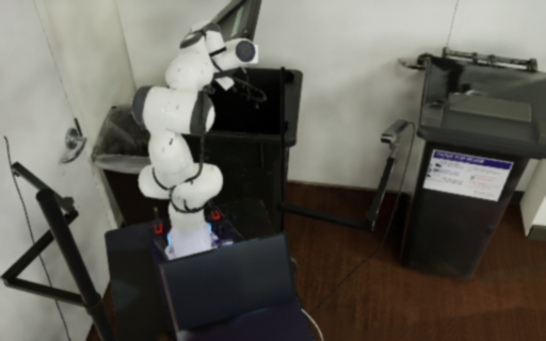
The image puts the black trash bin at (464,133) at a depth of 216 cm.
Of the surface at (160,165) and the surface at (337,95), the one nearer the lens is the surface at (160,165).
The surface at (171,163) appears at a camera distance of 155 cm.
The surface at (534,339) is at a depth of 269 cm.
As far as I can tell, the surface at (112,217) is 288 cm from the camera.
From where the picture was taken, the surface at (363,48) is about 267 cm away.
